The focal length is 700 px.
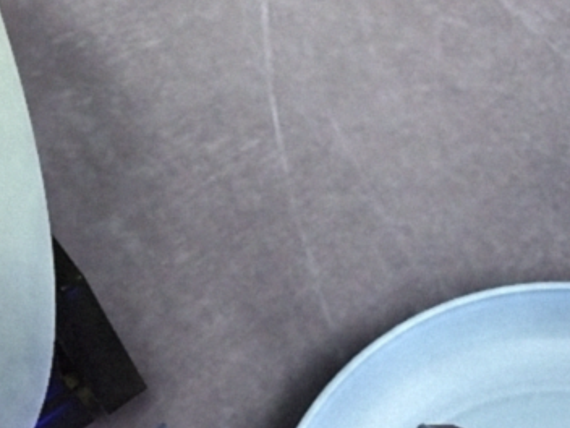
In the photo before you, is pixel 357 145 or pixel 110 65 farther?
pixel 110 65

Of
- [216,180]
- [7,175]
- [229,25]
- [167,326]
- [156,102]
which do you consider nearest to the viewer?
[7,175]

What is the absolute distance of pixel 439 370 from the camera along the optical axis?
9.12 inches

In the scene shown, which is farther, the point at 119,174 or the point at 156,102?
the point at 156,102

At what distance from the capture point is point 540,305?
0.23 m

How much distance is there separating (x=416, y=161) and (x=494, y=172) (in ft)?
0.10

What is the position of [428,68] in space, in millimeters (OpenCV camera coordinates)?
(64, -65, 322)

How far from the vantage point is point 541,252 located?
10.46 inches

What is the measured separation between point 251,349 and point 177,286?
0.126 feet

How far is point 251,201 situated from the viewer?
28.2 centimetres

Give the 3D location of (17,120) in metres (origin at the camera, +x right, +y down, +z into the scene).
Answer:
(-0.044, -0.015, 0.115)

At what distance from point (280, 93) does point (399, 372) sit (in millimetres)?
143

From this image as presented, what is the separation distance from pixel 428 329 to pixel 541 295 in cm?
3.9

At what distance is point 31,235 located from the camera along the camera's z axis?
0.12m

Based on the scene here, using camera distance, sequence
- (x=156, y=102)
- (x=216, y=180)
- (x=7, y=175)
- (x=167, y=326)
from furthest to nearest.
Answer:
(x=156, y=102) > (x=216, y=180) > (x=167, y=326) > (x=7, y=175)

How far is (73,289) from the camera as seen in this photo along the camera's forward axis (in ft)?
0.57

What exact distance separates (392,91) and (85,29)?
0.15 metres

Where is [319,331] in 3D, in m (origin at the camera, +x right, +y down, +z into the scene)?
(0.012, 0.042, 0.249)

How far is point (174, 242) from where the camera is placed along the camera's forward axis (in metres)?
0.27

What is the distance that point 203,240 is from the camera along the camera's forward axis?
0.27m

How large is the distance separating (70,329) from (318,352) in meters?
0.09

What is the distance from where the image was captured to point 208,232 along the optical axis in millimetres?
274

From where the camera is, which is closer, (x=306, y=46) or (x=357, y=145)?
(x=357, y=145)
